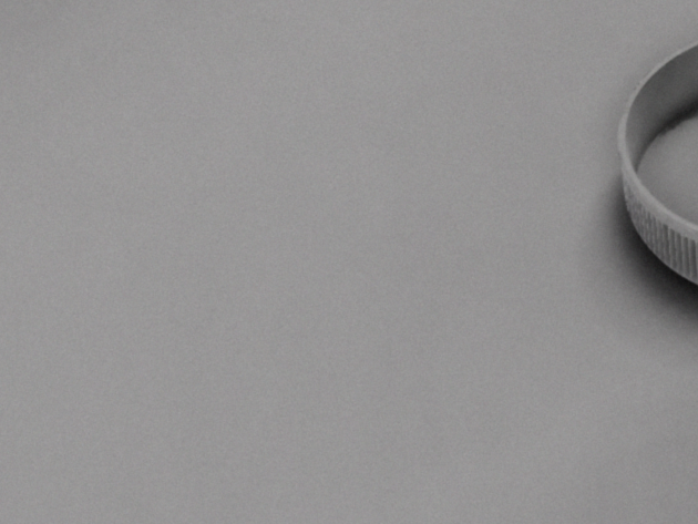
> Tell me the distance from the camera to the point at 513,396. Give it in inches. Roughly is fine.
6 inches.
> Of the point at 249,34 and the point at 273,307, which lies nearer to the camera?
The point at 273,307.
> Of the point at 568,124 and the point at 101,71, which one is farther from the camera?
The point at 101,71.
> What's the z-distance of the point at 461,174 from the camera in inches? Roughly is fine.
7 inches.
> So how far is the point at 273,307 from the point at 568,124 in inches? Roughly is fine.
2 inches.
